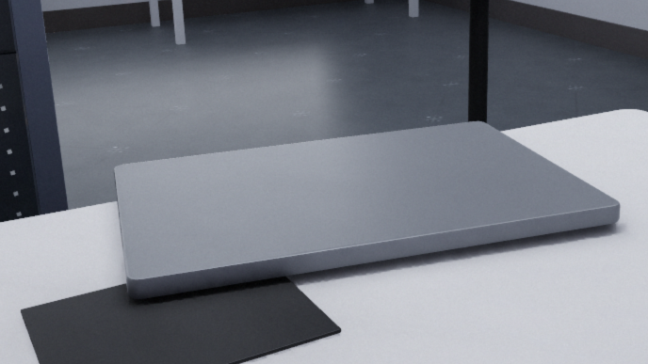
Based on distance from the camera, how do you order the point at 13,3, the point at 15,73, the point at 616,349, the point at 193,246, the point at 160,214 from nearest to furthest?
the point at 616,349 < the point at 193,246 < the point at 160,214 < the point at 13,3 < the point at 15,73

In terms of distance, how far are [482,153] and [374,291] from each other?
24.3 centimetres

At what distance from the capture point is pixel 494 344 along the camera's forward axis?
1.696 feet

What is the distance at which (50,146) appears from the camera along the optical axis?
0.934 metres

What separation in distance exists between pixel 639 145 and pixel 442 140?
0.196 metres

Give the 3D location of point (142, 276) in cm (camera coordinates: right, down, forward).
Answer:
(-11.9, 6.2, 57.1)

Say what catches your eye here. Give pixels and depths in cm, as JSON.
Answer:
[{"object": "laptop", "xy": [333, 220], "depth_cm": 64.6}]

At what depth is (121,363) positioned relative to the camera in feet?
1.664

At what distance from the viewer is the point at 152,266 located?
58.5 centimetres

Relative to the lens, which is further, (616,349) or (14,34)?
(14,34)

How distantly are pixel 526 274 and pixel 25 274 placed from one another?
35.5 cm

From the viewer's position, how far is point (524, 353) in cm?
50.7

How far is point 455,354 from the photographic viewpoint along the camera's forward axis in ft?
1.670

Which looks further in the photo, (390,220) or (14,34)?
(14,34)

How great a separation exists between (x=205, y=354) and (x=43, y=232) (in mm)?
245

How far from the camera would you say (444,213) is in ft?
2.134

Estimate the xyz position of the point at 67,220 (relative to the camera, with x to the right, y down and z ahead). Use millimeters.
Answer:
(-212, 32, 715)

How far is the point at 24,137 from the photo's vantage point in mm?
959
